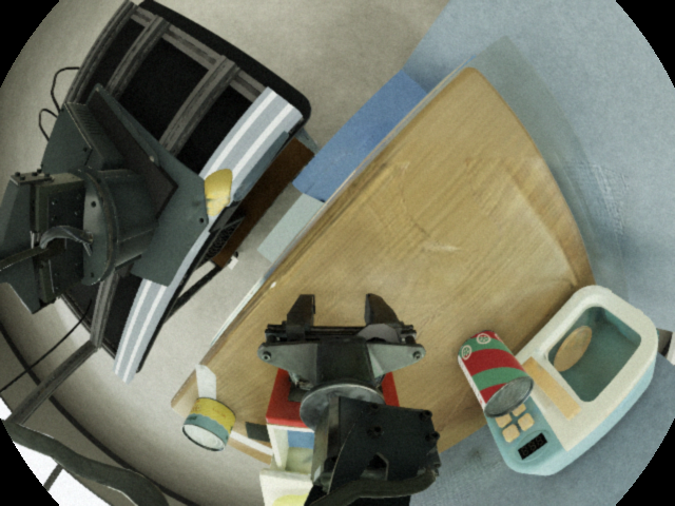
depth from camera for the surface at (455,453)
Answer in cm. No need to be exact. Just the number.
31
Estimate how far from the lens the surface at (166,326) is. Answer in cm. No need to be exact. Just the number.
103
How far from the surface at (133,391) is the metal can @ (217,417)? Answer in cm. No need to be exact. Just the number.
177
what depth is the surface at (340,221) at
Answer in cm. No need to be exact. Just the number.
22
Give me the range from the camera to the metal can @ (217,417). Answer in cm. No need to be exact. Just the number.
26
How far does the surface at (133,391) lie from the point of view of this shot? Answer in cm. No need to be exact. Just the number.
123
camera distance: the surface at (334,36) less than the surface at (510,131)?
No.
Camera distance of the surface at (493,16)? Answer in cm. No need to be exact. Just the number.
14
